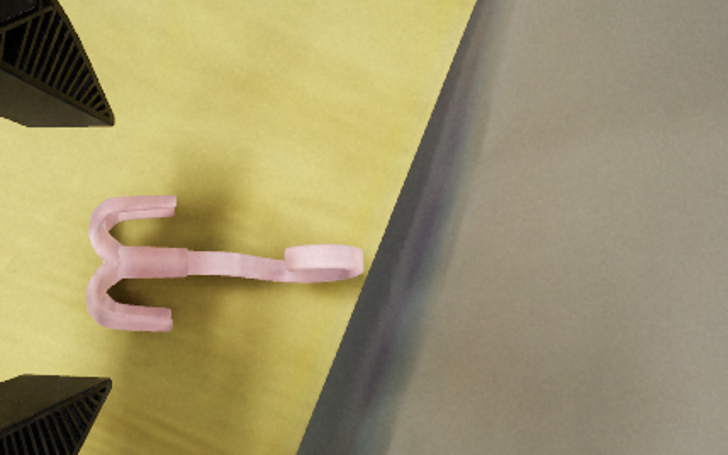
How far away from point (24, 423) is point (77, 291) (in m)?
0.149

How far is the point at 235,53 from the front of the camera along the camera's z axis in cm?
29.9

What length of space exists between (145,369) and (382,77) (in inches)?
7.06

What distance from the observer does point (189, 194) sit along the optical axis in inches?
11.39

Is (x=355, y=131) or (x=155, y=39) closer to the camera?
(x=155, y=39)

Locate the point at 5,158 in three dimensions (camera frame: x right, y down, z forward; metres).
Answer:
(-0.156, -0.030, 0.267)

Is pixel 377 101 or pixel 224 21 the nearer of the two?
pixel 224 21

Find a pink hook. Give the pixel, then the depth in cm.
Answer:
[114,258], 24.6 cm

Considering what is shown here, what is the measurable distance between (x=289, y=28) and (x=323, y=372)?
167 millimetres

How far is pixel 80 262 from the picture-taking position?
274 millimetres

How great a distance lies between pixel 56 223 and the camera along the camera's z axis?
0.272 m

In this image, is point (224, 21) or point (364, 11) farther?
point (364, 11)

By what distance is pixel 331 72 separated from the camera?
12.30 inches

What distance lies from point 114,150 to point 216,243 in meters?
0.062

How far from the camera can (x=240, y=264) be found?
27.2cm

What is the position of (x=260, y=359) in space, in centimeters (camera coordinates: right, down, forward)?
(-4.8, 6.1, 29.6)

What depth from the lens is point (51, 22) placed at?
145mm

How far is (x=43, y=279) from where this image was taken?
10.60 inches
